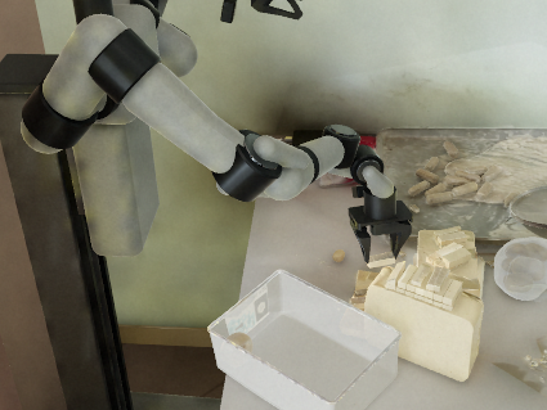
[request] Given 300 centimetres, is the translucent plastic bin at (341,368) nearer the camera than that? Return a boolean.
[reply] true
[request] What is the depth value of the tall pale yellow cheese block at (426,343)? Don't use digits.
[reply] one hundred forty-three centimetres
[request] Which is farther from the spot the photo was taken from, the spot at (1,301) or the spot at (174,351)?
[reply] the spot at (174,351)
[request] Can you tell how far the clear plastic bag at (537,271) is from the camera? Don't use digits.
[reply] one hundred fifty-six centimetres
